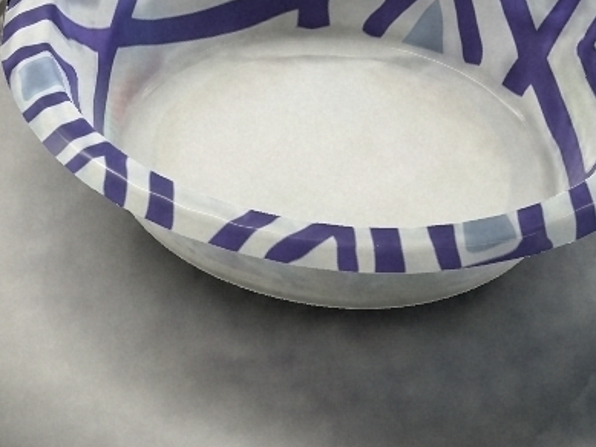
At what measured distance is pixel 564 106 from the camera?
505 mm

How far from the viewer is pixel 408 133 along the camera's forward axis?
0.508 metres

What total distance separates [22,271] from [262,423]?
0.220 feet

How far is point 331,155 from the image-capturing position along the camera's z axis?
50.1 cm

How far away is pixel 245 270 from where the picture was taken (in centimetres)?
45.2

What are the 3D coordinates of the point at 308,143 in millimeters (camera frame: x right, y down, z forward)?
(2, -19, 503)

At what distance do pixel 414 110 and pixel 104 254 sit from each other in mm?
89

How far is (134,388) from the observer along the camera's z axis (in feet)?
1.437

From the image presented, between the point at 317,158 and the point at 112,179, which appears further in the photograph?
the point at 317,158

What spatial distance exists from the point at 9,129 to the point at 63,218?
1.39 inches

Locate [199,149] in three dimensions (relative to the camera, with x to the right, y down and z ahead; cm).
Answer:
(-2.2, -1.7, 49.8)

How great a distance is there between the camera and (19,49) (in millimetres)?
466

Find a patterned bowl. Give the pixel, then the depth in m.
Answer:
(176, 55), 0.521 m

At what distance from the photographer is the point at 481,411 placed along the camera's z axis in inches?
17.38

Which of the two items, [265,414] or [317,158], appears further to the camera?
[317,158]

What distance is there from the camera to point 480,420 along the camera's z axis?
43.9 cm

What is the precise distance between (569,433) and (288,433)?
0.056 meters
